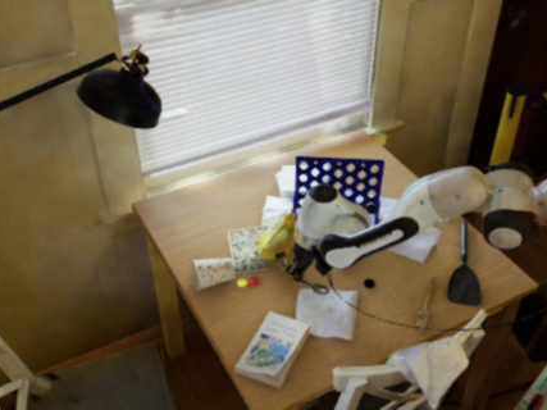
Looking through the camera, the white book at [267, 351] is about one hundred seventy-four centimetres away.
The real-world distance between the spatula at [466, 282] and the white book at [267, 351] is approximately sixty-one centimetres.
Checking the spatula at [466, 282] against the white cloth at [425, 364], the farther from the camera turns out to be the spatula.
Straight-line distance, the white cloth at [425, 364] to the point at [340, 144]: one hundred eleven centimetres.
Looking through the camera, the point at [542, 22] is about two hundred seventy-eight centimetres away.
